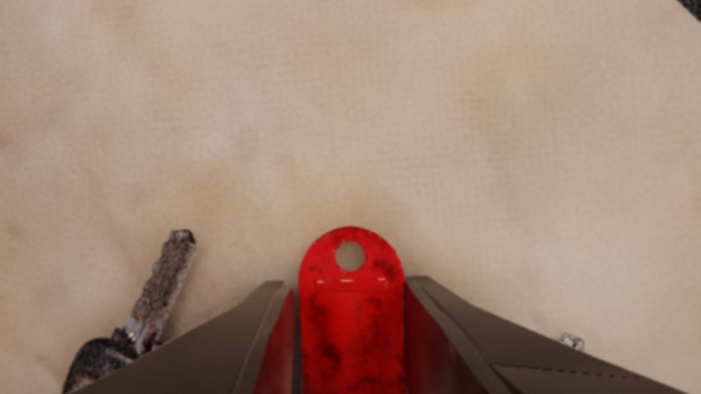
i need the depth for point (x=525, y=129)
I need it in mm.
Roughly 132 mm.
I need to know: is point (x=108, y=285) over 57 mm from the camera?
Yes.
Estimate how far the red key tag at (x=371, y=334) lies from point (x=199, y=17) in the physical scene. I need it in mm.
Roughly 76 mm.
Give me the range from the camera to the red key tag at (x=371, y=334). I need it in mm.
Roughly 127 mm.
How far does point (x=137, y=37) lie from the point of view of this shot, in mm?
Roughly 127 mm.
